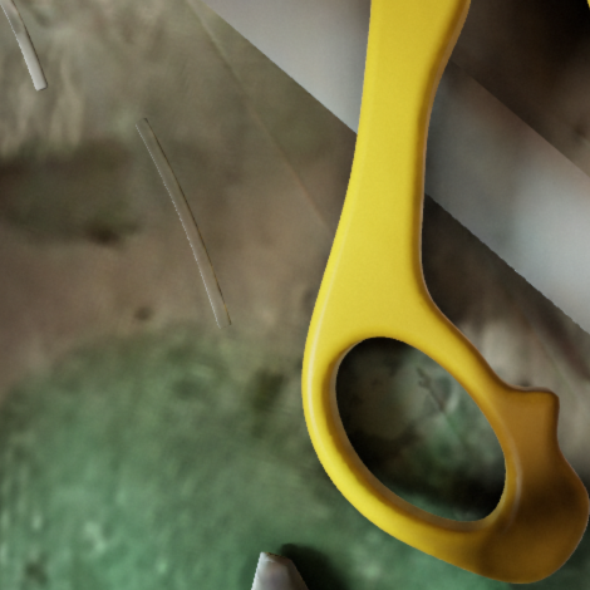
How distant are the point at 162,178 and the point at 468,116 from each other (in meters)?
0.053

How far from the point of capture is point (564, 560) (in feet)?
0.309

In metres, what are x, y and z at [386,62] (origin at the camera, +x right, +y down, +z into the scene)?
(0.013, -0.035, 0.100)

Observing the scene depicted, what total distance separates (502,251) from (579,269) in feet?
0.043

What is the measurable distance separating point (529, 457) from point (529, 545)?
12 mm

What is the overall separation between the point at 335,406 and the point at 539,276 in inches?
1.60

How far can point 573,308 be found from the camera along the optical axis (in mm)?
113

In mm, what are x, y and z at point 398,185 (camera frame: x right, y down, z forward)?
(15, -16, 99)

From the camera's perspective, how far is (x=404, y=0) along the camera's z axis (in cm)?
9.9

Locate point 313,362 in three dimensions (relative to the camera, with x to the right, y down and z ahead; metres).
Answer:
(0.003, 0.010, 0.102)

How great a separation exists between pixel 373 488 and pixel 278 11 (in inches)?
3.20

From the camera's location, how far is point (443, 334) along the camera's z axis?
0.320 feet

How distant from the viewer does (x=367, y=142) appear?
100 millimetres

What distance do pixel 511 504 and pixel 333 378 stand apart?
3.1cm

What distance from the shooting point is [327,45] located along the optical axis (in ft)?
0.378

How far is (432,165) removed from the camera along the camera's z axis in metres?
0.114

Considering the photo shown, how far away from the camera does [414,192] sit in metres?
0.099

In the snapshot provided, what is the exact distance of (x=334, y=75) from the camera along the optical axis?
11.5cm
